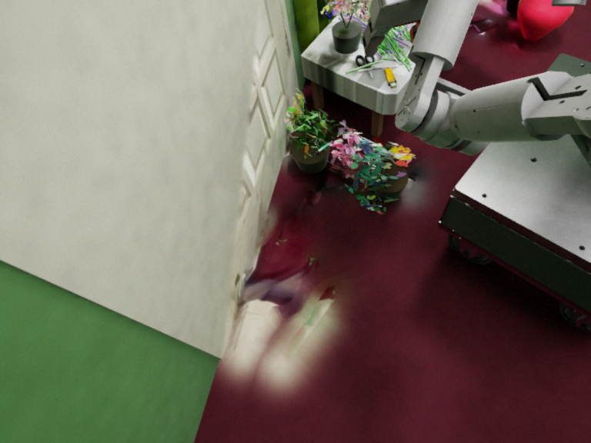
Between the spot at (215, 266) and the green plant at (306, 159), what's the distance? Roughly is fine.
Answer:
The vector from the spot at (215, 266) to the green plant at (306, 159) has a length of 54 centimetres.
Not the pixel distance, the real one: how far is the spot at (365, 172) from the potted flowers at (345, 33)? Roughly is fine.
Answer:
The real-world distance between the spot at (365, 172) and the potted flowers at (345, 33) is approximately 49 centimetres.
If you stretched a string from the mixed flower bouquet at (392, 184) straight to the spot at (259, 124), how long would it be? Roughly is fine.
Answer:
Taking depth into account, the mixed flower bouquet at (392, 184) and the spot at (259, 124) are 47 centimetres apart.
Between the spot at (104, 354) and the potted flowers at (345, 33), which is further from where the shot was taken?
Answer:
In terms of distance to the camera, between the potted flowers at (345, 33) and the spot at (104, 354) the larger belongs to the potted flowers at (345, 33).
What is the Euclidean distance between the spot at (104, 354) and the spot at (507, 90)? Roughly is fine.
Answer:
In the real scene, the spot at (104, 354) and the spot at (507, 90) are separated by 69 centimetres, point to point.
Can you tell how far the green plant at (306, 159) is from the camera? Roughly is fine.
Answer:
The z-distance from the camera to the green plant at (306, 159) is 130 centimetres.
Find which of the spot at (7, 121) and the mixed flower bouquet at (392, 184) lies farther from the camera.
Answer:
Of the spot at (7, 121) and the mixed flower bouquet at (392, 184), the camera is farther from the mixed flower bouquet at (392, 184).
